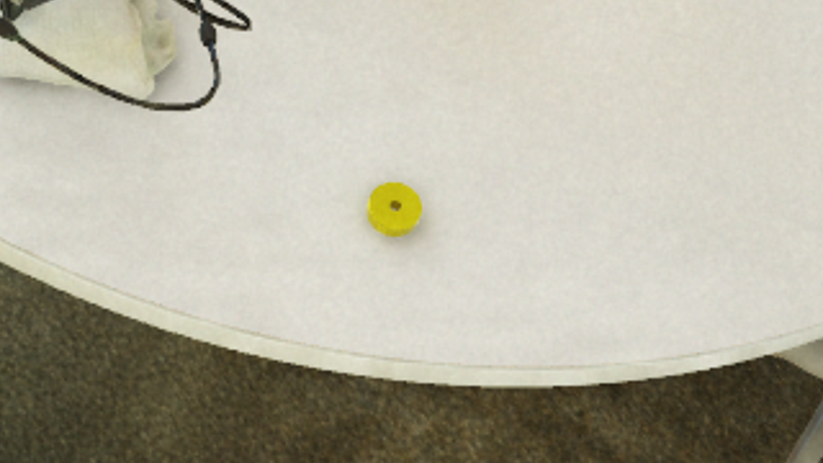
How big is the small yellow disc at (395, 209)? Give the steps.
Physical span ≈ 3.7 cm
Opposite edges: (365, 209), (421, 209)
Span in pixels = 421 - 365 = 56 px
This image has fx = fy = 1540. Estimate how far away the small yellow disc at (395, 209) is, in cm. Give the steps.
Distance = focal length · physical span / span in pixels = 1540 · 3.7 / 56 = 101.8 cm
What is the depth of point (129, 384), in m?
1.706
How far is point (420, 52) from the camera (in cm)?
109.2
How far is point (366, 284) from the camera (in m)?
1.003
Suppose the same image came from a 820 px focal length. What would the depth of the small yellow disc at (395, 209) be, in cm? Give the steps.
Distance = focal length · physical span / span in pixels = 820 · 3.7 / 56 = 54.2 cm
